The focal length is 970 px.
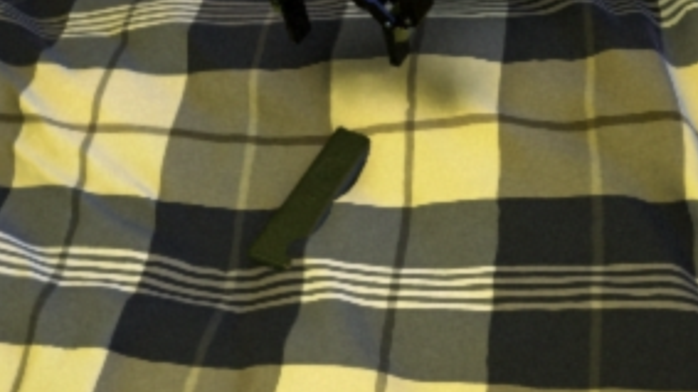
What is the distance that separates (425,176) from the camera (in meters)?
0.813

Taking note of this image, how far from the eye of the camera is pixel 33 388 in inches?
30.01

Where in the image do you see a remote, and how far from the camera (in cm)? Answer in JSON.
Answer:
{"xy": [314, 203], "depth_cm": 82.4}

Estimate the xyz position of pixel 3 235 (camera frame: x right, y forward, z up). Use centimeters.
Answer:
(-30.1, 85.5, -3.5)

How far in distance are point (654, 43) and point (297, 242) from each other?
1.141ft

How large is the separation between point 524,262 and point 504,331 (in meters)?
0.062

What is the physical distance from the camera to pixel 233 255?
0.834m

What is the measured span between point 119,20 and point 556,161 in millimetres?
490

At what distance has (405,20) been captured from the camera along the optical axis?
70.0 cm

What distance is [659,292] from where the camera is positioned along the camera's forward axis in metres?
0.684

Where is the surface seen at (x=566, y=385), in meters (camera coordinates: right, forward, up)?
(0.153, 0.676, -0.134)

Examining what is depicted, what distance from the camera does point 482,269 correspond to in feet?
2.452

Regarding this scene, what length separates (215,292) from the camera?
815 mm

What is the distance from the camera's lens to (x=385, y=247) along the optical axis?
0.788 metres

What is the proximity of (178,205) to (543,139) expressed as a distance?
1.054 ft
